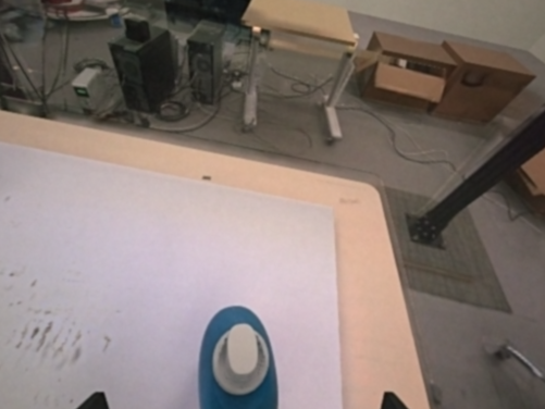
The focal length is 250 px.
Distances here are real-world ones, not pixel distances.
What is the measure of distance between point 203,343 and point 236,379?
0.04m

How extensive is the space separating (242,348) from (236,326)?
0.038ft

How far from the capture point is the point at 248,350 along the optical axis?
15.0 centimetres

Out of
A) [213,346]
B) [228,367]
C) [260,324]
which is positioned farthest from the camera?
[260,324]

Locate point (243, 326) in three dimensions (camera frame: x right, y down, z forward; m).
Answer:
(-0.019, 0.073, 0.156)

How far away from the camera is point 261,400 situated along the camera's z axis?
0.16 meters

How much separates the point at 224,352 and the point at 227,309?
0.144 feet

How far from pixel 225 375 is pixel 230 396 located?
0.057 ft

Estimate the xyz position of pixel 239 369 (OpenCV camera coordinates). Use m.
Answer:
(-0.019, 0.090, 0.144)

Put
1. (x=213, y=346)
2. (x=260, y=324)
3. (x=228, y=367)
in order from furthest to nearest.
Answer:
(x=260, y=324)
(x=213, y=346)
(x=228, y=367)

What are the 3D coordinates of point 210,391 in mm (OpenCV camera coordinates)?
(-38, 112, 157)

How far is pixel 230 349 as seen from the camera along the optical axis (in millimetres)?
148

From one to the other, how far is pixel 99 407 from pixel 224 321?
0.10 meters

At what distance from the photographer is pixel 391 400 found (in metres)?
0.09

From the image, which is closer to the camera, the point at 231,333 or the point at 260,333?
the point at 231,333

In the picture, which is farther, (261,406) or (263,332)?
(263,332)

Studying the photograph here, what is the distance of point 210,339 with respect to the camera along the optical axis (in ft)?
0.57

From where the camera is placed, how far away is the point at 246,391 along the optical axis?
0.15 metres

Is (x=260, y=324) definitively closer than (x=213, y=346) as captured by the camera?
No

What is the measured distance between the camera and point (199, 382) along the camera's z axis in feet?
0.56

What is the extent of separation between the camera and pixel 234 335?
0.501 ft

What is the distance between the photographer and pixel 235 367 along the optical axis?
0.14 m

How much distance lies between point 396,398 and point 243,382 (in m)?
0.09
